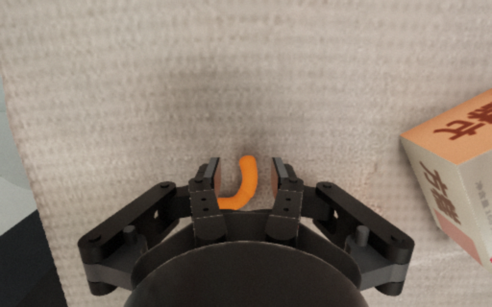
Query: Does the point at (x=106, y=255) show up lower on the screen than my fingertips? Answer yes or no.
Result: yes
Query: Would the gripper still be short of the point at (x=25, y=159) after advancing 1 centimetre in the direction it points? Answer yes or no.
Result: yes
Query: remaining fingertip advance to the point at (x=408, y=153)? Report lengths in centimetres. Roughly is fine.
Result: 2 centimetres
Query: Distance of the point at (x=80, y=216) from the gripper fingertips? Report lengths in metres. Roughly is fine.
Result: 0.16 metres
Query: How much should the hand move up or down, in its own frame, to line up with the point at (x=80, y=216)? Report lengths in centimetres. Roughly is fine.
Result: 5 centimetres down
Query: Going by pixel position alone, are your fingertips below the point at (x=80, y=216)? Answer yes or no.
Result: no
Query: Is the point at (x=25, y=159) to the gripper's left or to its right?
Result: left
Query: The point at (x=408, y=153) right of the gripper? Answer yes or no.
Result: yes
